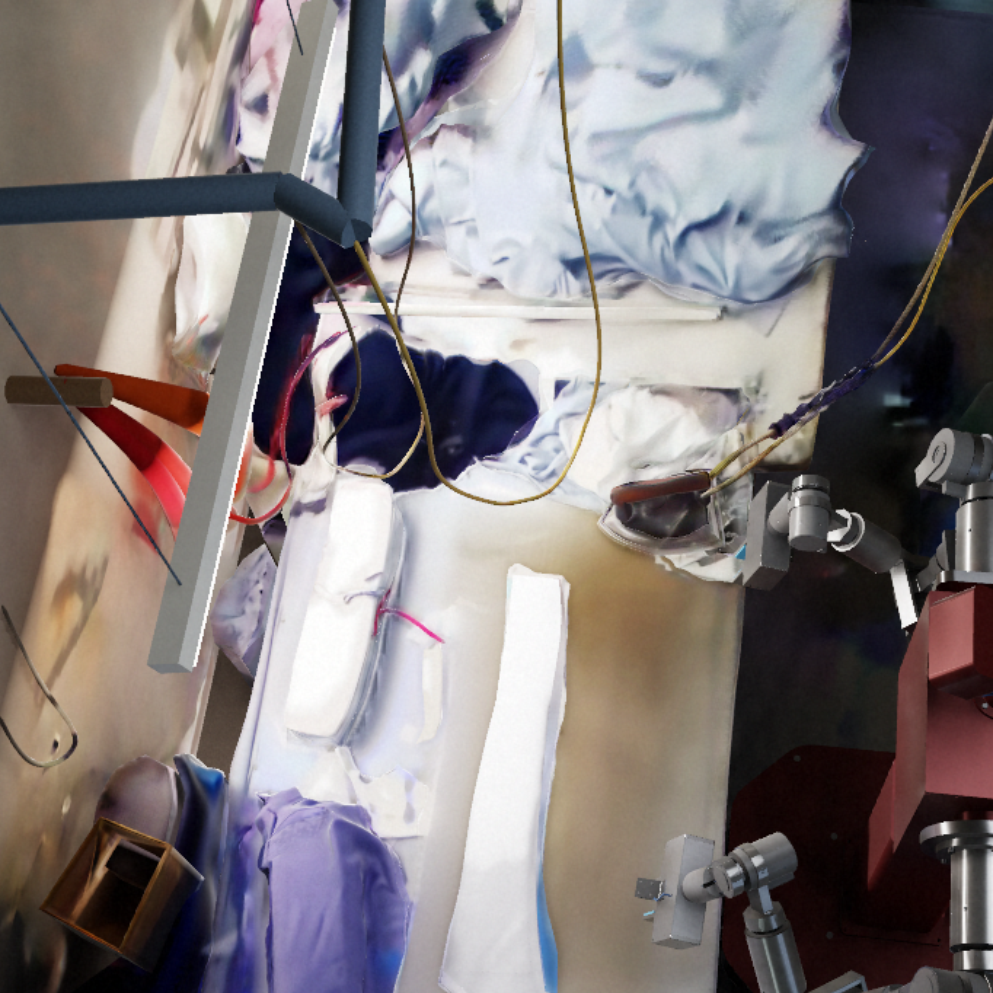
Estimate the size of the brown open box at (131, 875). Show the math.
Real size ≈ 17.9 cm
Endpoints: (93, 944), (153, 837)
Apparent size = √((153 − 93)² + (944 − 837)²) = 123 px
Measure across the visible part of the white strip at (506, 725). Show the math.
Real size ≈ 64.8 cm
Endpoints: (489, 972), (517, 575)
Apparent size = √((517 − 489)² + (972 − 575)²) = 398 px
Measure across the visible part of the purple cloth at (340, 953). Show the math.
Real size ≈ 21.7 cm
Endpoints: (266, 958), (404, 950)
Apparent size = √((404 − 266)² + (958 − 950)²) = 138 px
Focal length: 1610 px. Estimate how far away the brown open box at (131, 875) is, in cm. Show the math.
Distance from the camera = focal length × real size / apparent size = 1610 × 17.9 / 123 = 234.3 cm
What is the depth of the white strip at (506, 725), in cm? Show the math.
Distance from the camera = focal length × real size / apparent size = 1610 × 64.8 / 398 = 262.1 cm
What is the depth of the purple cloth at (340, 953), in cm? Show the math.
Distance from the camera = focal length × real size / apparent size = 1610 × 21.7 / 138 = 253.2 cm
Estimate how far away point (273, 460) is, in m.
2.847
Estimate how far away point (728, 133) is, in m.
2.940
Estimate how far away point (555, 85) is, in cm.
309.5
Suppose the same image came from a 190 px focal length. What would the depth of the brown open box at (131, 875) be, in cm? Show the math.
Distance from the camera = focal length × real size / apparent size = 190 × 17.9 / 123 = 27.7 cm
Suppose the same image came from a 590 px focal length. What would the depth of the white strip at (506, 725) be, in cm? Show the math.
Distance from the camera = focal length × real size / apparent size = 590 × 64.8 / 398 = 96.1 cm
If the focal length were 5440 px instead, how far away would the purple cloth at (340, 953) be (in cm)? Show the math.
Distance from the camera = focal length × real size / apparent size = 5440 × 21.7 / 138 = 855.4 cm
